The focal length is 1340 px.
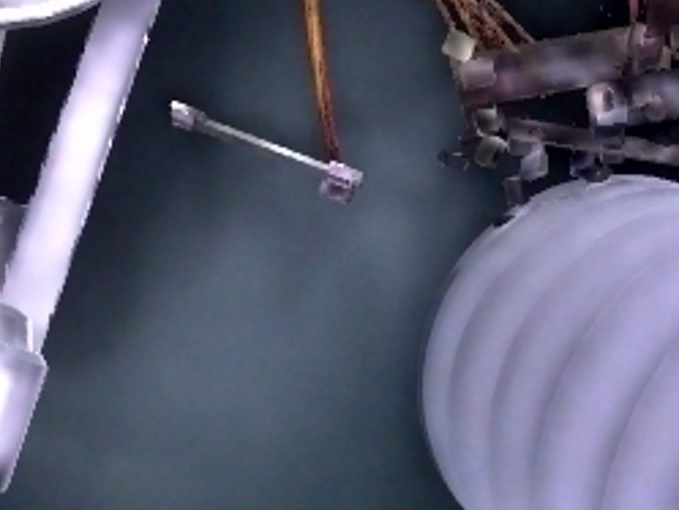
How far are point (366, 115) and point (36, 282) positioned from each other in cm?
9.7

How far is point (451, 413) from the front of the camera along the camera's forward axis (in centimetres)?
32.0

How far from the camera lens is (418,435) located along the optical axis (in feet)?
1.186

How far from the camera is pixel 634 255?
0.879ft

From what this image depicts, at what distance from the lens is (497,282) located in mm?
318

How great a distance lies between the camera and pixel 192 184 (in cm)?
34.3

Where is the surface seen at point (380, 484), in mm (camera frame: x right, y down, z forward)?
(11, 62, 362)

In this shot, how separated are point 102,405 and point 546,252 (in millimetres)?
123

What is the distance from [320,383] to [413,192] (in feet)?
0.185

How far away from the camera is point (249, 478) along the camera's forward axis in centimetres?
35.6

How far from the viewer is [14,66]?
0.332 meters

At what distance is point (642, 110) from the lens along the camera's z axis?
0.336 metres

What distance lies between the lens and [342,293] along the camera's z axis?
0.353 metres

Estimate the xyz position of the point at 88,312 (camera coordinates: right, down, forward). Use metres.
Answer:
(-0.065, 0.015, 0.343)

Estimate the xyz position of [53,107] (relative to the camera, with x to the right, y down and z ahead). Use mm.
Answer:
(-72, -37, 335)
